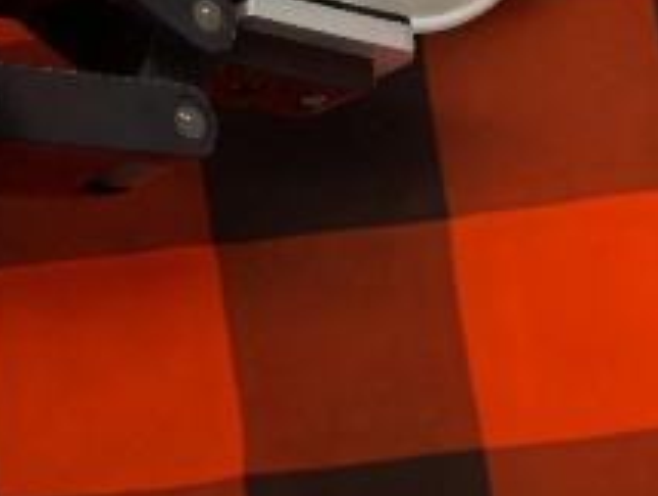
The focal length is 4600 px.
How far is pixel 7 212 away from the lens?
77.6 cm

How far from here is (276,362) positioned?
76.6 centimetres

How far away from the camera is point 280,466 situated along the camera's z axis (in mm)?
761

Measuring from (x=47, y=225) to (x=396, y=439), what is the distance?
7.0 centimetres

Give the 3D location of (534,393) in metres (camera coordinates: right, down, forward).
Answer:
(0.034, 0.024, 0.763)

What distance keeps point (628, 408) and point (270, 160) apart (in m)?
0.074

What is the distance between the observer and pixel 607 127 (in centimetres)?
77.7

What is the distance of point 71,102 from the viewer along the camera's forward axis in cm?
68.0

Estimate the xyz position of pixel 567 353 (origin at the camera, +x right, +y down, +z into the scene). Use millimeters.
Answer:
(40, 18, 765)

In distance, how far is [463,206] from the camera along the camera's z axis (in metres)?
0.774

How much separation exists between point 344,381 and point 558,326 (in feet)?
0.121

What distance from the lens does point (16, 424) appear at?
0.764 meters

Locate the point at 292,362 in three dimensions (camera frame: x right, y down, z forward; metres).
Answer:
(-0.006, 0.019, 0.766)

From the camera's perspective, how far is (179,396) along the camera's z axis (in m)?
0.765

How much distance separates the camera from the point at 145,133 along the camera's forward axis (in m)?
0.688
